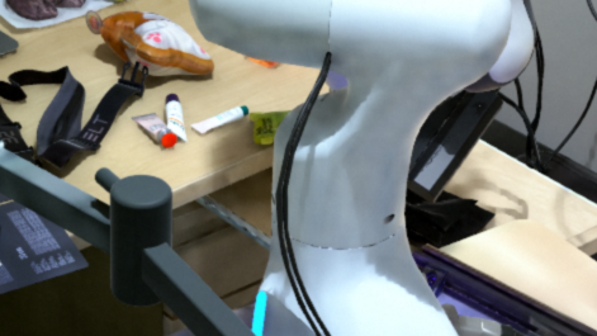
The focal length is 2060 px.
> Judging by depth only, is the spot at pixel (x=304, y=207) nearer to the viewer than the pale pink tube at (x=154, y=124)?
yes
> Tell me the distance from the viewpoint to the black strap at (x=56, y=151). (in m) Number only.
2.18
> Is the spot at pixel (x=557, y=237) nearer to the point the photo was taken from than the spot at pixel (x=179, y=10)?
yes
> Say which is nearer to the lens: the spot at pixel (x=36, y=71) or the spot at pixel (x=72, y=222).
spot at pixel (x=72, y=222)
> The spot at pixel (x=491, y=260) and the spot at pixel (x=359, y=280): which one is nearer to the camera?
spot at pixel (x=359, y=280)
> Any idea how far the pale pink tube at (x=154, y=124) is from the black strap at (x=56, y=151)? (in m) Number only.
0.14
